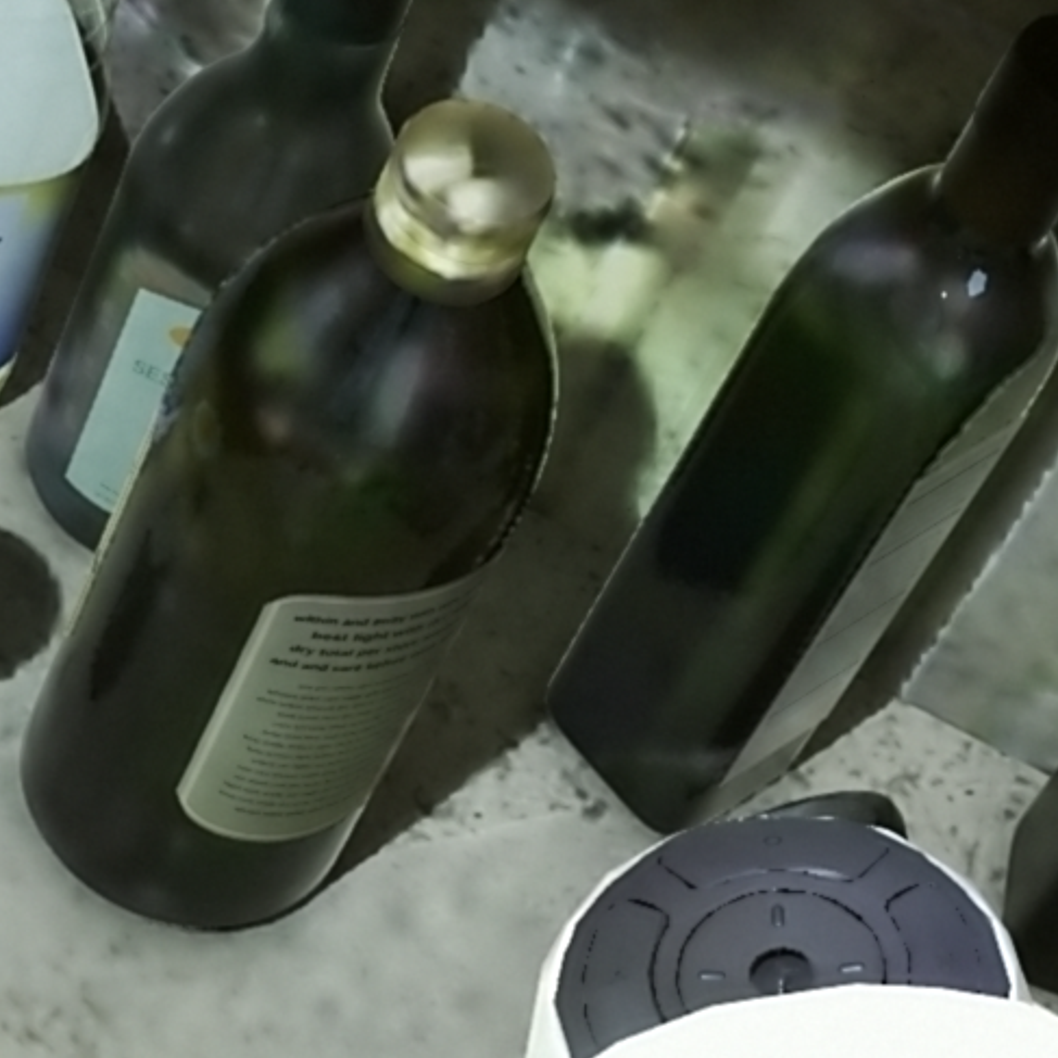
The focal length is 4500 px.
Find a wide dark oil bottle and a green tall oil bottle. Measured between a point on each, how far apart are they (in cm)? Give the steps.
Wide dark oil bottle: pixel (361, 565), depth ≈ 96.3 cm
Green tall oil bottle: pixel (878, 307), depth ≈ 100.9 cm
Difference across the image ≈ 12.5 cm
Depth difference = 100.9 - 96.3 = 4.6 cm
Straight-line distance = √(difference across the image² + depth difference²) = √(12.5² + 4.6²) = 13.3 cm
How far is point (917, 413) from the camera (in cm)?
101.5
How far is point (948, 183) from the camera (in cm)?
99.7
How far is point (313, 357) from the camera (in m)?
0.938
